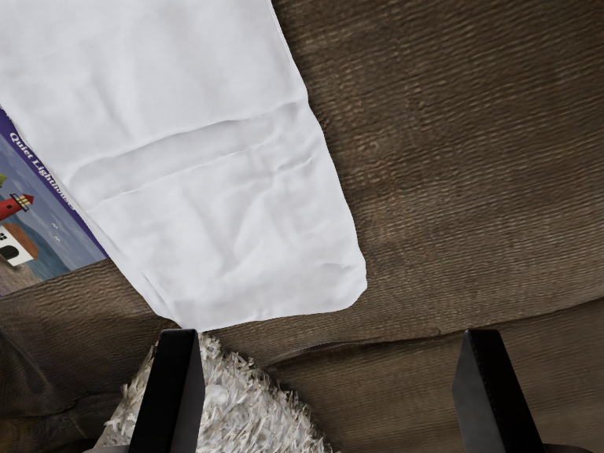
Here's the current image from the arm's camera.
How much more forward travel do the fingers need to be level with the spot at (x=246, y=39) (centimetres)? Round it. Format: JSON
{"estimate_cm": 23}
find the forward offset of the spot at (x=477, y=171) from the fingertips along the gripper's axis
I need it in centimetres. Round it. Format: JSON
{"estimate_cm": 23}
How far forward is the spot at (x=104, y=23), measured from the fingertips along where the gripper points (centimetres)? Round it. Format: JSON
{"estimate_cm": 23}
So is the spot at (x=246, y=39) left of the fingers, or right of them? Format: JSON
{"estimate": "left"}
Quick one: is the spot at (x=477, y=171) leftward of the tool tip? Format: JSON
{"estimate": false}
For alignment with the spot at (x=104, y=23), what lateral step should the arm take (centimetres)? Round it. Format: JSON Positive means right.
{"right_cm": -11}
